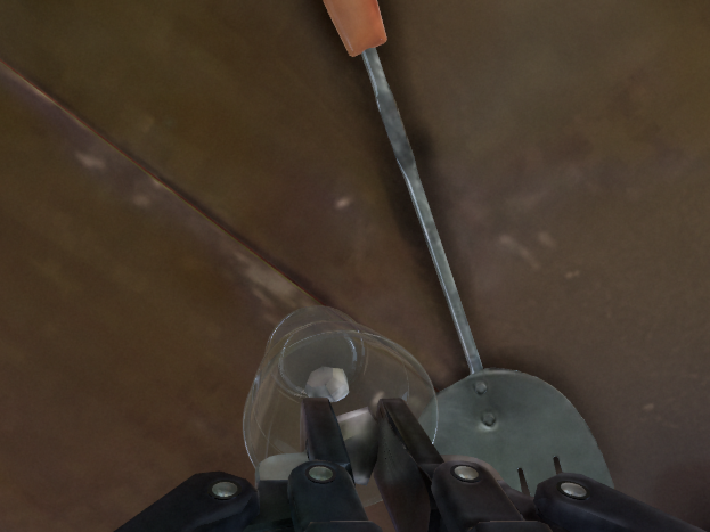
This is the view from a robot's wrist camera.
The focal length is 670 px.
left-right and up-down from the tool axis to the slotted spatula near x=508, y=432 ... Right by 2.7in and down by 1.2in.
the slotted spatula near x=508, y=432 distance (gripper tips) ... 3.7in.
